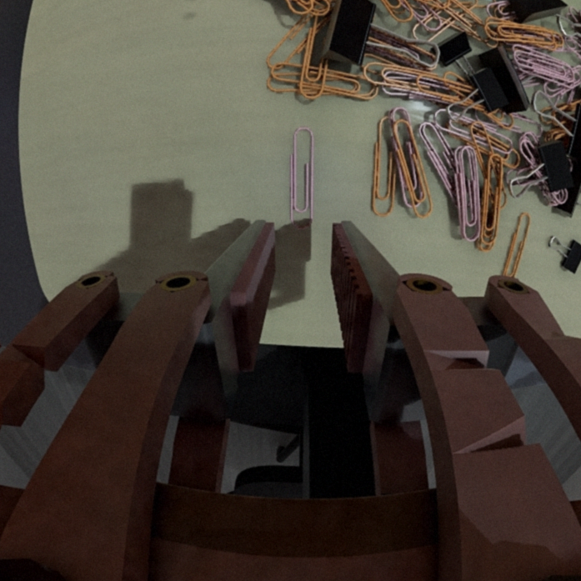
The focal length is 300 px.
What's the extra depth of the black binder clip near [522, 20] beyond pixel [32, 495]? 6.2cm, approximately.
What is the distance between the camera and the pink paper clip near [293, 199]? Somewhere near 13.4cm.
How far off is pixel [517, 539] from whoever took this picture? It's roughly 1.1cm from the lens.
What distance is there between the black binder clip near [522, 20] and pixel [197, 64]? Straight line: 16.5cm.
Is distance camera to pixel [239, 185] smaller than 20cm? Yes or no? Yes
